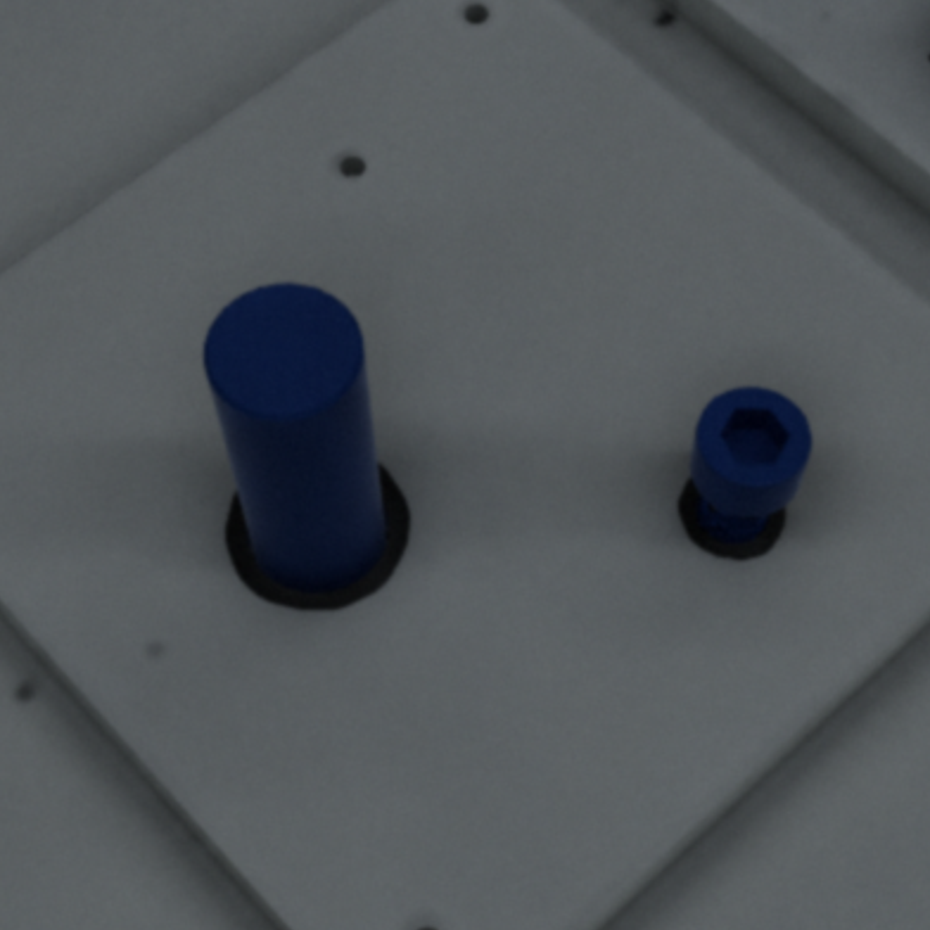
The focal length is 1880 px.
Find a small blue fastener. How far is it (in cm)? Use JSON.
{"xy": [755, 428], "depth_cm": 21.3}
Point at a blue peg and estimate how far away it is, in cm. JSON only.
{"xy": [297, 392], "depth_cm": 18.4}
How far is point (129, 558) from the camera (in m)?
0.222
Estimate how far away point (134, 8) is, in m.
0.269
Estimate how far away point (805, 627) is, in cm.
21.7
